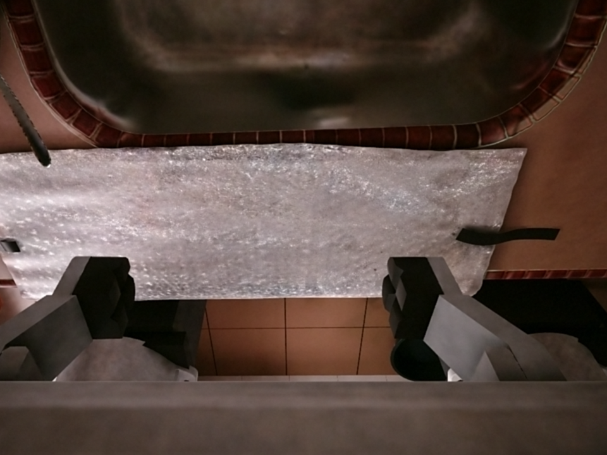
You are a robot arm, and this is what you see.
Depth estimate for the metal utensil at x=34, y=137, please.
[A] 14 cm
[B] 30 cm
[B]
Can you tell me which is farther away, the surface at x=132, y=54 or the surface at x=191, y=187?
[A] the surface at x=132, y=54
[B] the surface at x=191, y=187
[A]
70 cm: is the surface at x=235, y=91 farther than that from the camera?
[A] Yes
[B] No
[B]
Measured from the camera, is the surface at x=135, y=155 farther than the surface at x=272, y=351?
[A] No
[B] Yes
[A]
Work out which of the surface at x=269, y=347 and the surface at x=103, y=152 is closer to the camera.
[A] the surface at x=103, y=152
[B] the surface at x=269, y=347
[A]
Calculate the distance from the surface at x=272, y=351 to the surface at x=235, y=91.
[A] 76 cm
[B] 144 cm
[B]
